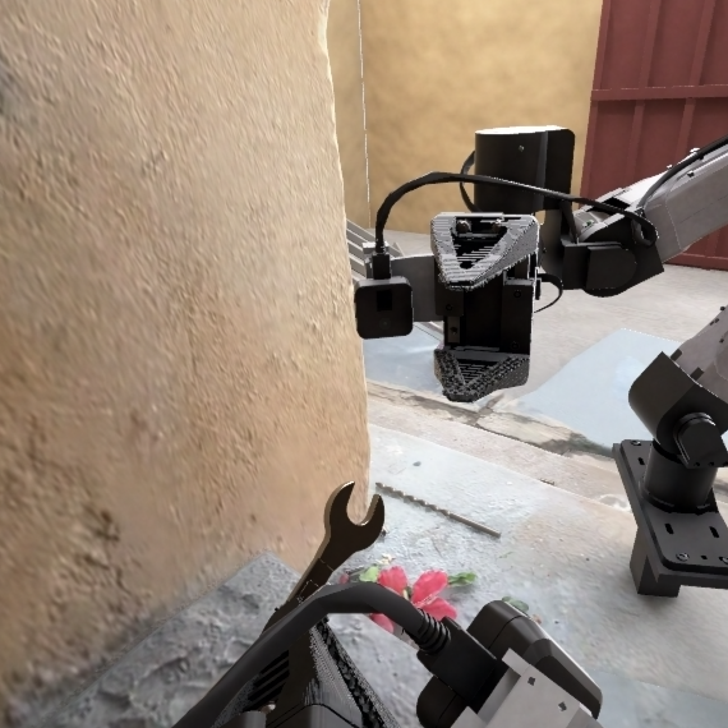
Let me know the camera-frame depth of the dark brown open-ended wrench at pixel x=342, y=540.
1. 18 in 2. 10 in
2
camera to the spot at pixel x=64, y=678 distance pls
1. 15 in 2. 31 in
1
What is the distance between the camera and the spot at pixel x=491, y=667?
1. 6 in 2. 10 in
1
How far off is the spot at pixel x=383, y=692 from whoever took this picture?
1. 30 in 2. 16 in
2
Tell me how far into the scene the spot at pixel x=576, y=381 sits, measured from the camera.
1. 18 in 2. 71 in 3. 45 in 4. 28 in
2
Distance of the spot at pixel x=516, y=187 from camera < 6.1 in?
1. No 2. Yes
1
